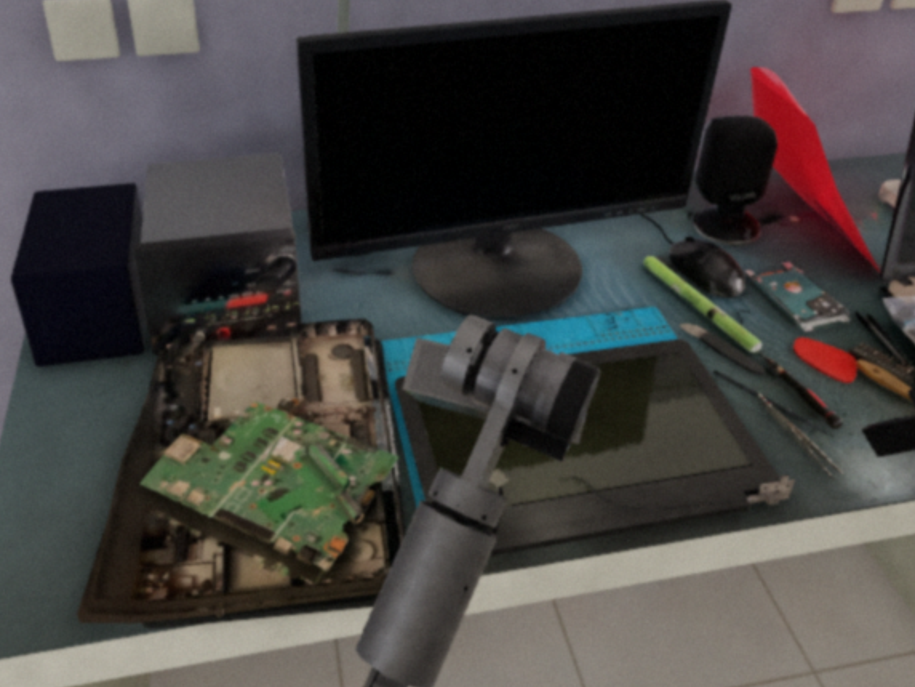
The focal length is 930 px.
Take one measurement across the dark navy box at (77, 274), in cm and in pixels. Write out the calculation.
True span ≈ 22.2 cm
Endpoints: (71, 189), (85, 361)
Apparent span = √((85 - 71)² + (361 - 189)²) = 173 px
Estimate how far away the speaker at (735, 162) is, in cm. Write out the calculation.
True span ≈ 18.9 cm
Endpoints: (720, 245), (744, 115)
Apparent span = √((744 - 720)² + (245 - 115)²) = 132 px
Distance from the camera = focal length × true span / apparent span = 930 × 18.9 / 132 = 133.2 cm
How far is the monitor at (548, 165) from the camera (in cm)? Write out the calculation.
True span ≈ 50.8 cm
Endpoints: (305, 187), (697, 152)
Apparent span = √((697 - 305)² + (187 - 152)²) = 394 px
Distance from the camera = focal length × true span / apparent span = 930 × 50.8 / 394 = 119.9 cm
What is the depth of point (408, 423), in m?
1.014
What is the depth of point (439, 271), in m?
1.245
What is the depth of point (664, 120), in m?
1.167
